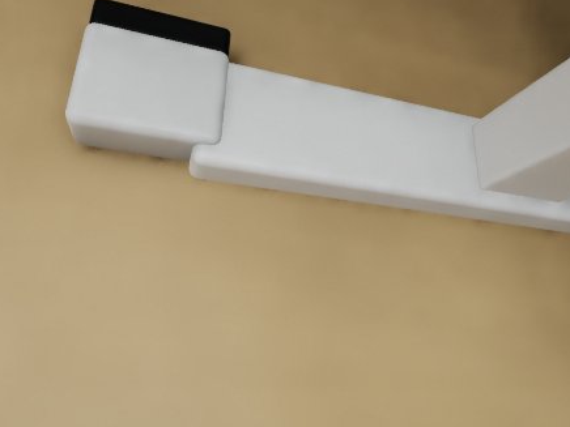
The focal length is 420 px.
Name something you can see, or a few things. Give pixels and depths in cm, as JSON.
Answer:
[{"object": "white block", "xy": [174, 109], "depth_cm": 22.5}]

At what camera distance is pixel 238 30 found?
295 millimetres

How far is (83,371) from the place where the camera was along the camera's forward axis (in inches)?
8.16

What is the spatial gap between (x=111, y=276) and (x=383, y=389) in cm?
16.9

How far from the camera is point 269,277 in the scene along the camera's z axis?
0.249 m

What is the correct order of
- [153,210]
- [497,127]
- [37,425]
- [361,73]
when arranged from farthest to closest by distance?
1. [361,73]
2. [497,127]
3. [153,210]
4. [37,425]

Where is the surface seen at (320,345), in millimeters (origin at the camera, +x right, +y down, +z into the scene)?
(21, 77, 246)

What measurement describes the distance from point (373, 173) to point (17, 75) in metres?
0.216

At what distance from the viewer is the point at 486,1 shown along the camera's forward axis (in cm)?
38.8

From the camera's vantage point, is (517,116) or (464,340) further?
(464,340)

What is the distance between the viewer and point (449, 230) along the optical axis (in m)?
0.298

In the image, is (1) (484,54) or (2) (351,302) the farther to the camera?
(1) (484,54)

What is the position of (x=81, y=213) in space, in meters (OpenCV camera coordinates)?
(-0.111, 0.000, 0.228)

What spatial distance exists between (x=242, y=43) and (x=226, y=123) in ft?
0.289

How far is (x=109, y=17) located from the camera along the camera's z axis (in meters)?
0.237

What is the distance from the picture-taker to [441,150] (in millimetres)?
278

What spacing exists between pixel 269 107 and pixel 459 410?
0.719ft

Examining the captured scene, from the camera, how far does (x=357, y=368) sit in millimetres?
249
